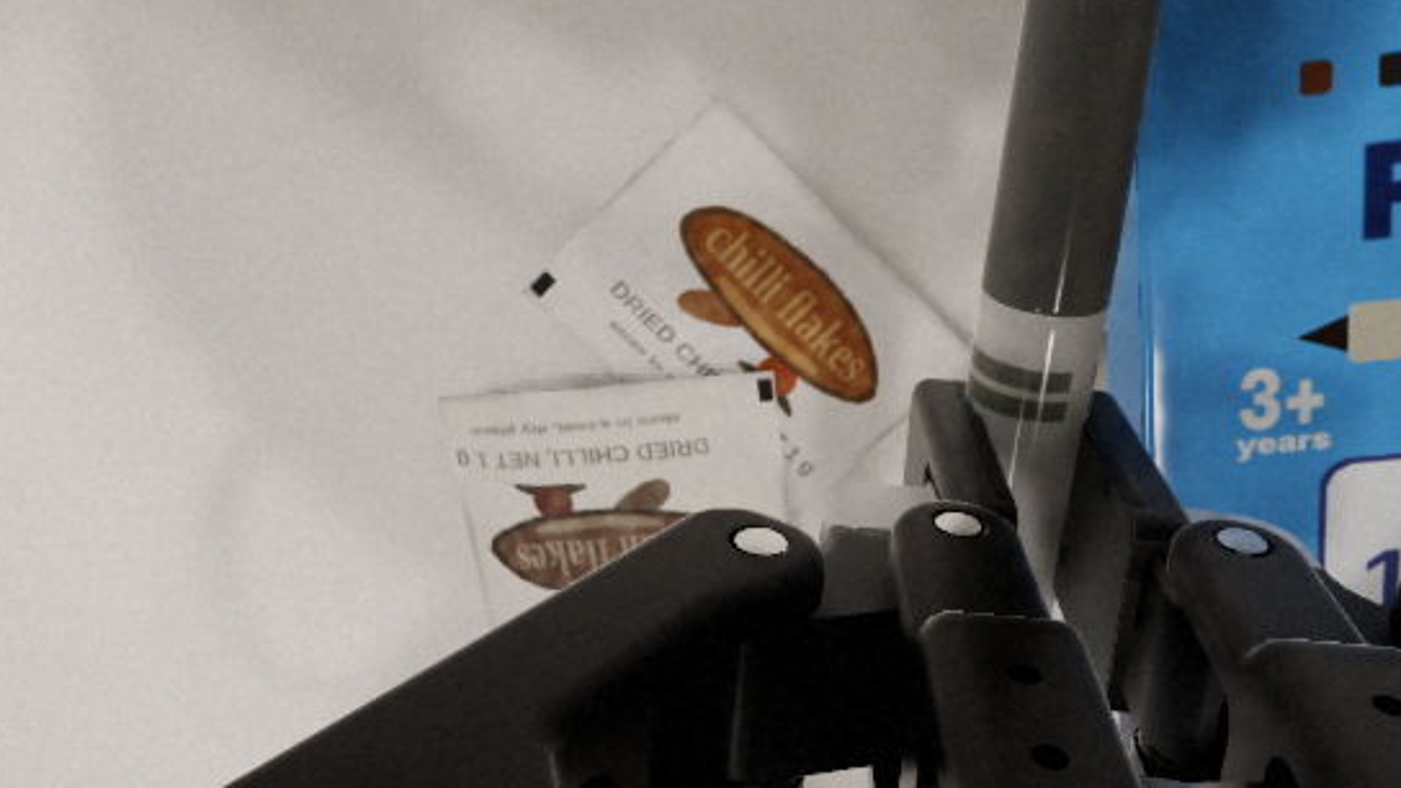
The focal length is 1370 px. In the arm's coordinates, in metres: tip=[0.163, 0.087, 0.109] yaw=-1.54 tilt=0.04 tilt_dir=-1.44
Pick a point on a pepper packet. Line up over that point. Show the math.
Pepper packet: pixel (709, 305)
Spot straight below the gripper: (925, 292)
Offset right in the picture ≈ -0.036 m
Offset up in the picture ≈ -0.004 m
Picture right, in the arm's axes = (cos(yaw), sin(yaw)) = (cos(-1.54), sin(-1.54)) = (0.031, -1.000)
Picture up, in the arm's axes = (-sin(yaw), cos(yaw)) = (1.000, 0.031)
Move = offset right · picture right + offset up · picture up = -0.036 · (0.031, -1.000) + (-0.004) · (1.000, 0.031) = (-0.005, 0.036) m
New position = tip + move = (0.163, 0.087) + (-0.005, 0.036) = (0.158, 0.123) m
Distance to move = √((-0.005)² + 0.036²) = 0.036 m
Lined up to begin with (within 0.02 m)? 0.036 ≥ 0.02, so no
